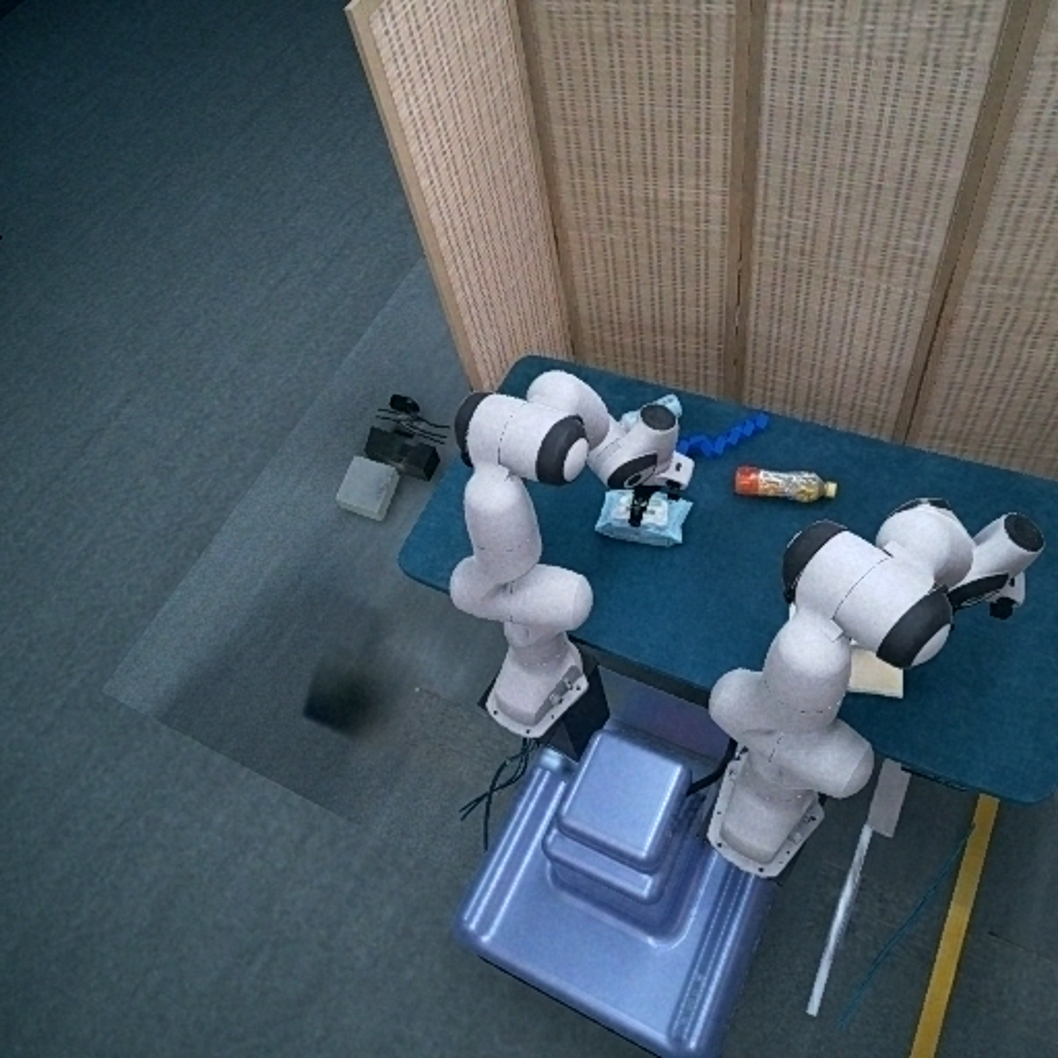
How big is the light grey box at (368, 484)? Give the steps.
Actual span ≈ 19.4 cm
Edges: (357, 514), (377, 463)
Apparent span = √((377 - 357)² + (514 - 463)²) = 55 px
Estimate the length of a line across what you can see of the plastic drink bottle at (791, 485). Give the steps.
Actual span ≈ 19.0 cm
Edges: (736, 481), (826, 488)
Apparent span = √((826 - 736)² + (488 - 481)²) = 90 px
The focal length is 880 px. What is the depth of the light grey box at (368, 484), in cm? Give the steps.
Depth = focal length · actual span / apparent span = 880 · 19.4 / 55 = 310.4 cm
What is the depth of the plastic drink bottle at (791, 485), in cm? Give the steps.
Depth = focal length · actual span / apparent span = 880 · 19.0 / 90 = 185.8 cm
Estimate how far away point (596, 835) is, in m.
1.62
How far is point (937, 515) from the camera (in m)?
1.13
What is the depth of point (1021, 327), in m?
2.03
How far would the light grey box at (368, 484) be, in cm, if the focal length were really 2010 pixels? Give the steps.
Depth = focal length · actual span / apparent span = 2010 · 19.4 / 55 = 709.0 cm
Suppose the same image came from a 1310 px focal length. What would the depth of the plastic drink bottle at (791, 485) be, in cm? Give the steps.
Depth = focal length · actual span / apparent span = 1310 · 19.0 / 90 = 276.6 cm
